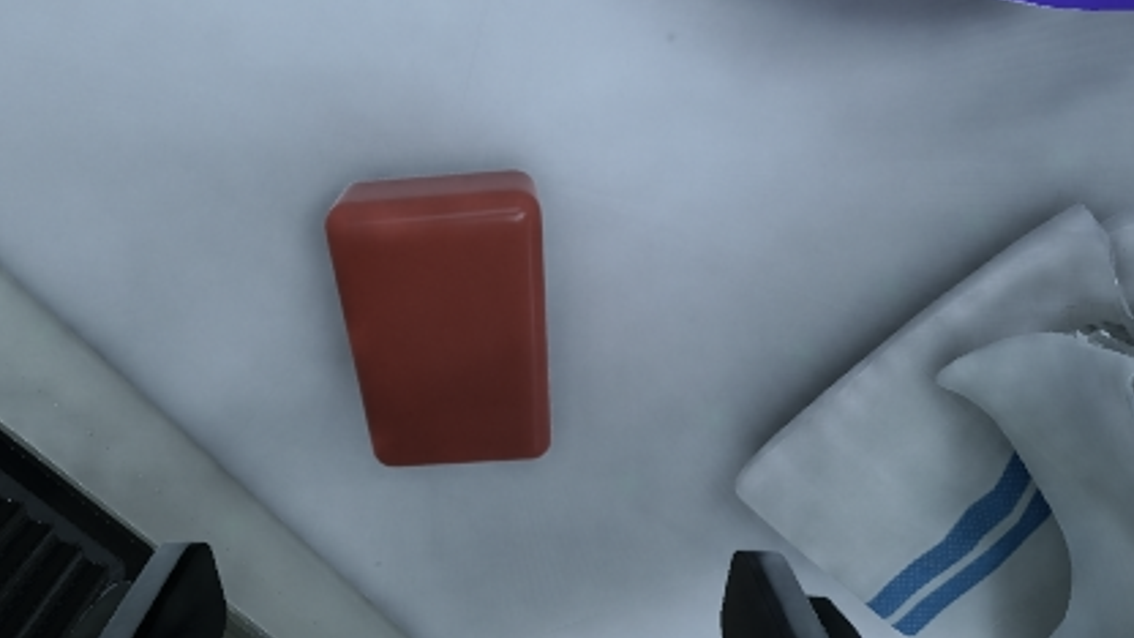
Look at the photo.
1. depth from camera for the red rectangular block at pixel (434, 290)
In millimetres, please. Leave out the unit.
180
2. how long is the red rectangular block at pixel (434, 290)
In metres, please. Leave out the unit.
0.099
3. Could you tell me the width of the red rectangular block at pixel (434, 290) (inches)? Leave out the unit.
2.5
